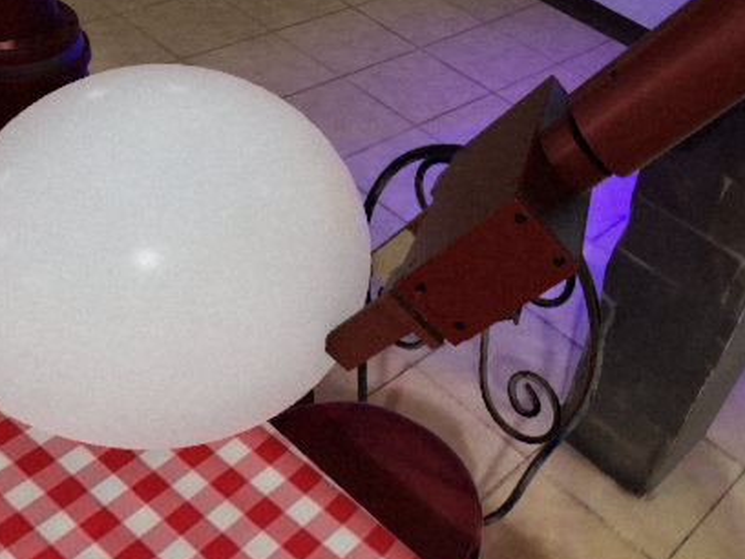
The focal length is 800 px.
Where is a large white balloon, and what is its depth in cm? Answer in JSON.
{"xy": [159, 247], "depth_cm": 35.1}
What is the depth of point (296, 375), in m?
0.42
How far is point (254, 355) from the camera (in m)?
0.39
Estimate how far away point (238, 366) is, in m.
0.39
